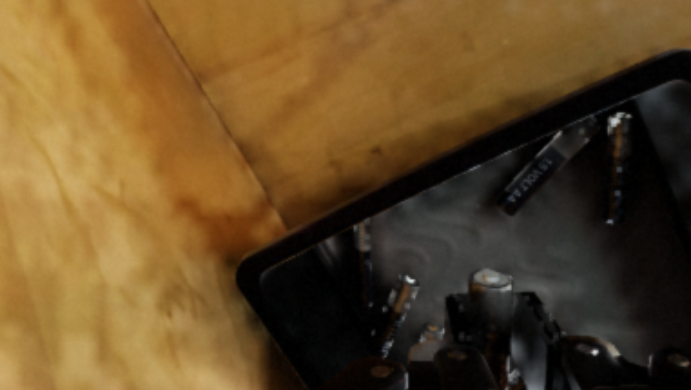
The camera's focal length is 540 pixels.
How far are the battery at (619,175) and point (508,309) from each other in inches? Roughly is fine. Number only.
3

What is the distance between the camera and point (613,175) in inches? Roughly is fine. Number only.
8

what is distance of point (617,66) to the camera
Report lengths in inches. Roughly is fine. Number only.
8

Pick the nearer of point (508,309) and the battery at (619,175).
point (508,309)

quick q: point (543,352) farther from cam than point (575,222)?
no

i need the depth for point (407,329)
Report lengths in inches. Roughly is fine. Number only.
10

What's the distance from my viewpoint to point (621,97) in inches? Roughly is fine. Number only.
6

